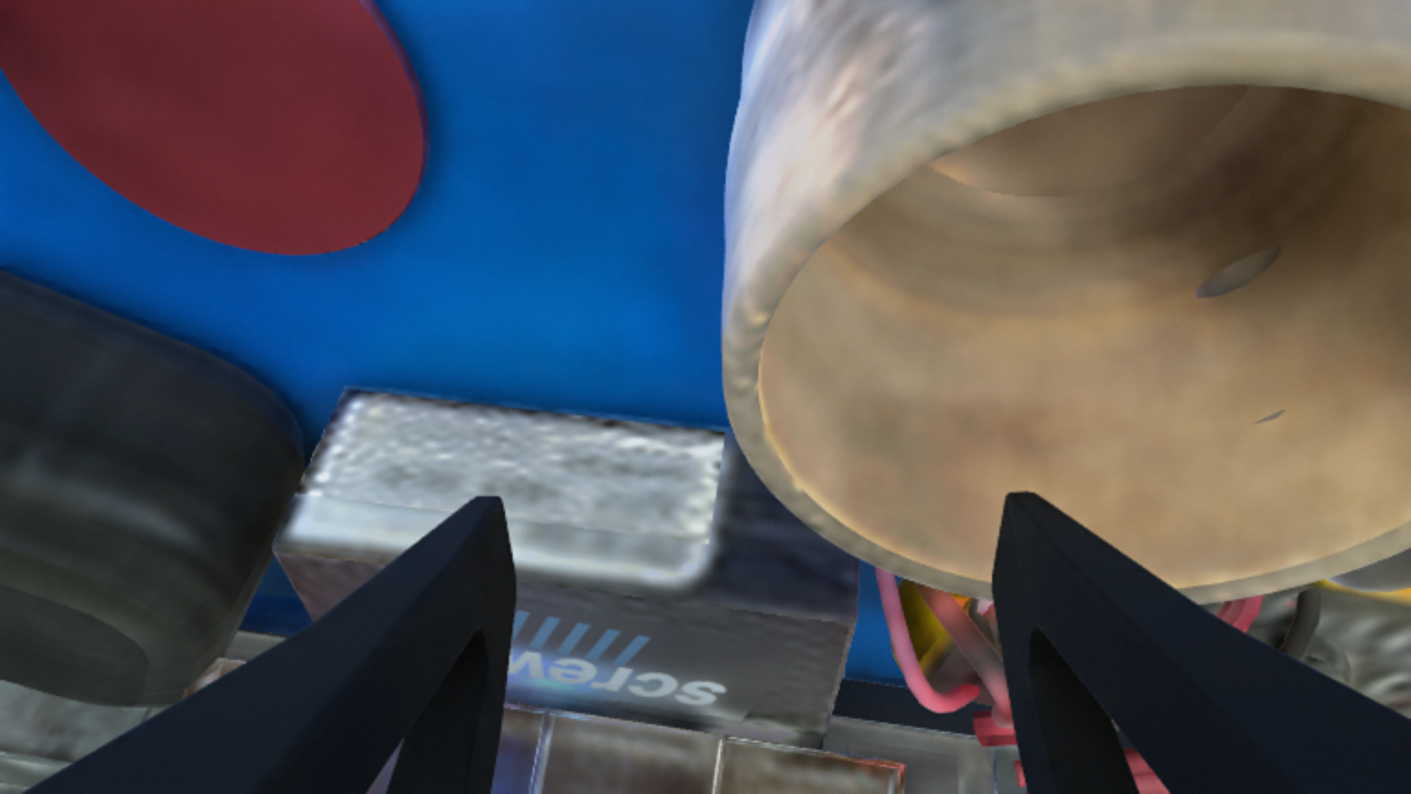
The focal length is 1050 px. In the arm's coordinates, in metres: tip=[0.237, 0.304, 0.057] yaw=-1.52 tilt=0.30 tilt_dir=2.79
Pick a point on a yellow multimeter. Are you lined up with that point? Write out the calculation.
Yellow multimeter: pixel (1303, 625)
Going straight down, the gripper lands at: (809, 57)
Offset right in the picture ≈ 0.110 m
Offset up in the picture ≈ -0.102 m
Picture right, in the arm's axes = (cos(yaw), sin(yaw)) = (cos(-1.52), sin(-1.52)) = (0.051, -0.999)
Picture up, in the arm's axes = (-sin(yaw), cos(yaw)) = (0.999, 0.051)
Move = offset right * picture right + offset up * picture up = 0.110 * (0.051, -0.999) + (-0.102) * (0.999, 0.051) = (-0.096, -0.115) m
Goal = tip + move = (0.237, 0.304) + (-0.096, -0.115) = (0.141, 0.189) m
Length of the move = sqrt((-0.096)^2 + (-0.115)^2) = 0.150 m
Lined up (within 0.02 m)? 0.150 >= 0.02, so no
